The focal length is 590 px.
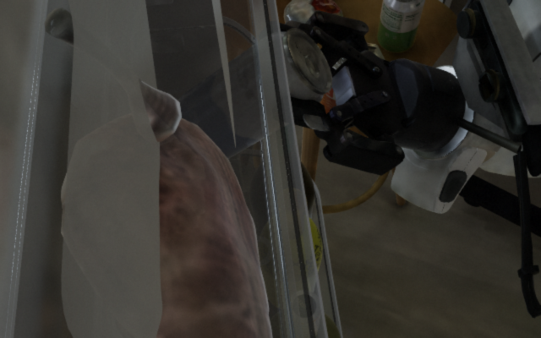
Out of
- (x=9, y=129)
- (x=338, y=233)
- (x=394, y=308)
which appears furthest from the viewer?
(x=338, y=233)

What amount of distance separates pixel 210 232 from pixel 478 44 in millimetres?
310

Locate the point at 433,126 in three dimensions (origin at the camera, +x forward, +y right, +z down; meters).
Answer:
(0.490, 0.134, -0.035)

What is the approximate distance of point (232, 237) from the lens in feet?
0.974

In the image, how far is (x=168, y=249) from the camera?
0.263 metres

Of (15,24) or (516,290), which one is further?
(516,290)

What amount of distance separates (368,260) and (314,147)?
0.458 metres

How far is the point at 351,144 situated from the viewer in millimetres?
430

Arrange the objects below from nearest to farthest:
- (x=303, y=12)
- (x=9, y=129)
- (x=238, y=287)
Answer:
(x=9, y=129) < (x=238, y=287) < (x=303, y=12)

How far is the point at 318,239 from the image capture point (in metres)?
0.624

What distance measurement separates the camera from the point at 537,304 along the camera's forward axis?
400 mm

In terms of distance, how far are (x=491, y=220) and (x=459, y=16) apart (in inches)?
44.43

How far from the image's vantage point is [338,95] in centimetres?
48.3

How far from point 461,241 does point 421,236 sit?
3.93 inches

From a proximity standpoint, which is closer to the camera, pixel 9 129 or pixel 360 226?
pixel 9 129

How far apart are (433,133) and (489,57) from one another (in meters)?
0.074

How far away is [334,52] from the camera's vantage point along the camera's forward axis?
0.480 metres

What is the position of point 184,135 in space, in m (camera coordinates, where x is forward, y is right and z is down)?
(0.323, -0.047, -0.018)

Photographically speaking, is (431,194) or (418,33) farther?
(418,33)

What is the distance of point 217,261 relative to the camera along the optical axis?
275 millimetres

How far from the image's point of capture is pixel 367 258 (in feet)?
4.823

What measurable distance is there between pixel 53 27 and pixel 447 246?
139.3 centimetres

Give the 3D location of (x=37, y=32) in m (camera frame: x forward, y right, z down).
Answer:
(0.301, -0.118, -0.069)
